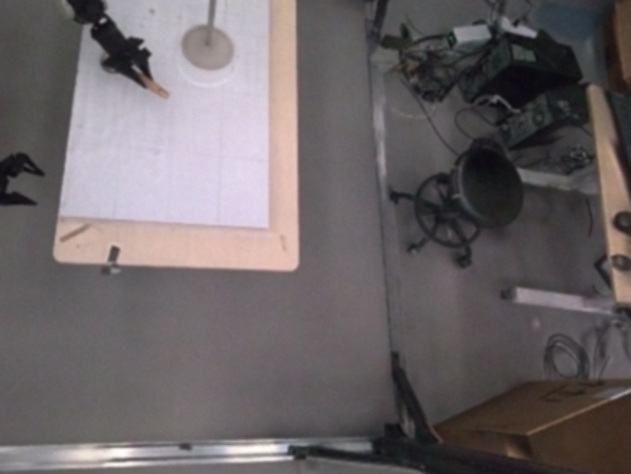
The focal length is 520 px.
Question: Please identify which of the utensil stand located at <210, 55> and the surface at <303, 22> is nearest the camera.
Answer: utensil stand located at <210, 55>

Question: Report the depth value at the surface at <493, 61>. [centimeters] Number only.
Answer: 228

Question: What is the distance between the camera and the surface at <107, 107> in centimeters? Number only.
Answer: 136

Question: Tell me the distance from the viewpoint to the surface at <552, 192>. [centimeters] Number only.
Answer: 247

